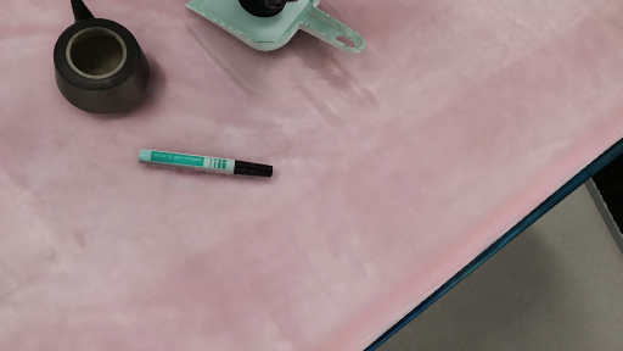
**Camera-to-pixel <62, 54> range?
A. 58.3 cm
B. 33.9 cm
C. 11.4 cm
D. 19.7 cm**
A

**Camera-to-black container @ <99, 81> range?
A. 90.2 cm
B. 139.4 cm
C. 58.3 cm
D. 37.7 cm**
C

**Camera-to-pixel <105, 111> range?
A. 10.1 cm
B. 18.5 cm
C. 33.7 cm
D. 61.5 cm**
D

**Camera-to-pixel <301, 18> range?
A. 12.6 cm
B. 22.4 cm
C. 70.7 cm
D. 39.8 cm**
C

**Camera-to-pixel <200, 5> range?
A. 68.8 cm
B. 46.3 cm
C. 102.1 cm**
A

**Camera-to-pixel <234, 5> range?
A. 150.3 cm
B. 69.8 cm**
B

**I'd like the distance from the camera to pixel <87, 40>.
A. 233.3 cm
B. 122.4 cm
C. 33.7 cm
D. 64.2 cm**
D

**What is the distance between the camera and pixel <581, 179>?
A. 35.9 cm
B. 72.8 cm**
B

